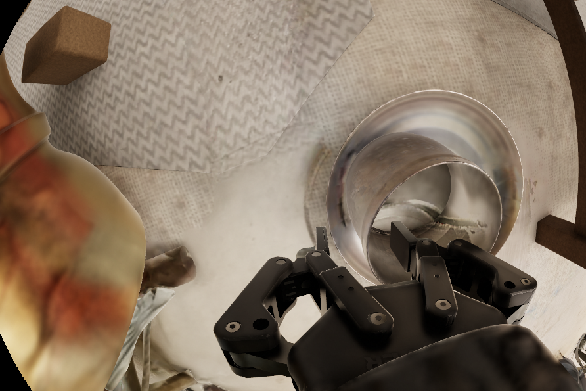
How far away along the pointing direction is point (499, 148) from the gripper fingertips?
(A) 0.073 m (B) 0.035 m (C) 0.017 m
A
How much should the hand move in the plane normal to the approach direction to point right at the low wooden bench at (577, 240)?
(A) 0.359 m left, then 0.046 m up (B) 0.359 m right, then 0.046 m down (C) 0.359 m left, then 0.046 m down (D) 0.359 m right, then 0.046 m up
B
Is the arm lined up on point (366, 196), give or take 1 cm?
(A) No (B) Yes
A
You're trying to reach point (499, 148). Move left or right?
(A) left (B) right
B
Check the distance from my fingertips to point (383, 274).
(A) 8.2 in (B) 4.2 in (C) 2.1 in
C
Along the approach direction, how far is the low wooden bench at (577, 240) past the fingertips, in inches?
0.4 in
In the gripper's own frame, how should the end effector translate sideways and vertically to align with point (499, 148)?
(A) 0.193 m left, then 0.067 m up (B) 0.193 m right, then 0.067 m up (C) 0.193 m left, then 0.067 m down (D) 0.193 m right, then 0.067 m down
B
